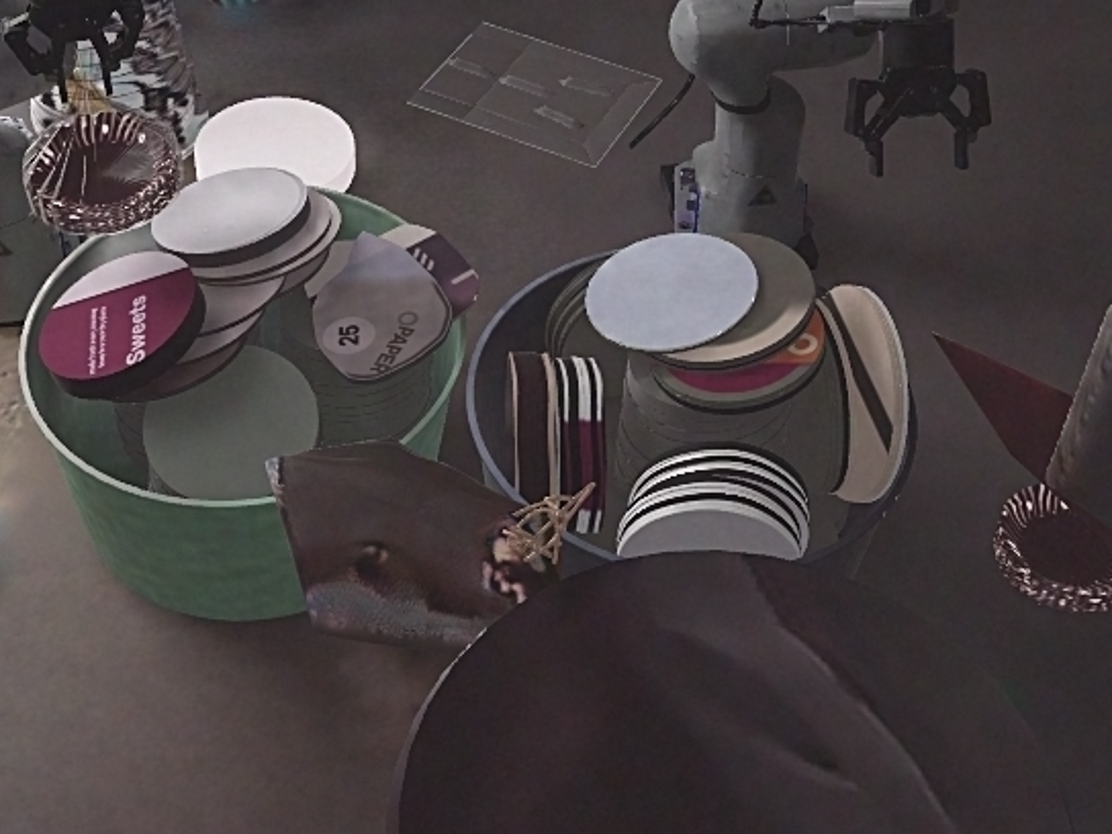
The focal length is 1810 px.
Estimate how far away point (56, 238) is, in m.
2.233
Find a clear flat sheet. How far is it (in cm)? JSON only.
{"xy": [599, 105], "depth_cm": 263.7}
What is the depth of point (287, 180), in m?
2.063
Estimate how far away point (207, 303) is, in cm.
193.2
